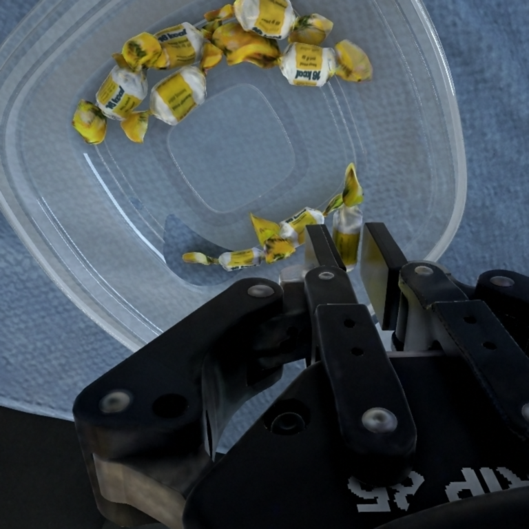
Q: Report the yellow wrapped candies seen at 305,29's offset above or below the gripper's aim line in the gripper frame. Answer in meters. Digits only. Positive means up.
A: 0.072
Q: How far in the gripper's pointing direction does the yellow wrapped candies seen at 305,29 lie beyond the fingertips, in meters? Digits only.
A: 0.079
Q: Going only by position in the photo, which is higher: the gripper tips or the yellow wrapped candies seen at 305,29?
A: The yellow wrapped candies seen at 305,29
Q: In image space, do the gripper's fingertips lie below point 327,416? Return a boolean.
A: False
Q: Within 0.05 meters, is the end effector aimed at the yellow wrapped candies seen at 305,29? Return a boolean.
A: False
